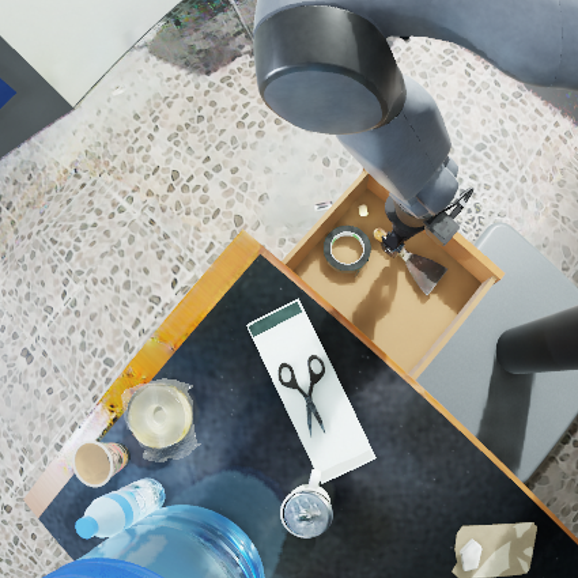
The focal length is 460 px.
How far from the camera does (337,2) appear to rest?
9.72 inches

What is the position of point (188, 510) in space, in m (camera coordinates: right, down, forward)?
(-0.159, 0.356, 0.661)

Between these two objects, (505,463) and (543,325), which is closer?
(543,325)

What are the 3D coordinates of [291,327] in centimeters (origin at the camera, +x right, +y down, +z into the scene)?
(0.5, 6.3, 76.0)

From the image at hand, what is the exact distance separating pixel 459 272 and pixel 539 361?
28.0 cm

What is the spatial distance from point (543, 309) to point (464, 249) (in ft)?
1.765

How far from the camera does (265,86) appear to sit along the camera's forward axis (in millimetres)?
276

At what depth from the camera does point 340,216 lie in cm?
95.8

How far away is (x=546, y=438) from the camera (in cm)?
110.9

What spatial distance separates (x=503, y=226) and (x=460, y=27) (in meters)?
1.126

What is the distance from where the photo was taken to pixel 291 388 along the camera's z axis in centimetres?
73.3

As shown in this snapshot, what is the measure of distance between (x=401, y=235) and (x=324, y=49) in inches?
21.82

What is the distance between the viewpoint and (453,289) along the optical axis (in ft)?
2.967

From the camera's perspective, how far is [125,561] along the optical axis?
1.435 ft

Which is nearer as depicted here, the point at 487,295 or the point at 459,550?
the point at 459,550

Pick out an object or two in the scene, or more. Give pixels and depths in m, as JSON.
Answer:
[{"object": "white rectangular slab", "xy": [342, 438], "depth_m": 0.714}, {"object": "drink cup", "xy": [91, 454], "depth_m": 0.660}]

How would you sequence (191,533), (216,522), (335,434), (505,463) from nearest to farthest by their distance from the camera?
1. (191,533)
2. (216,522)
3. (335,434)
4. (505,463)

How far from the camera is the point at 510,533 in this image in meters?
0.645
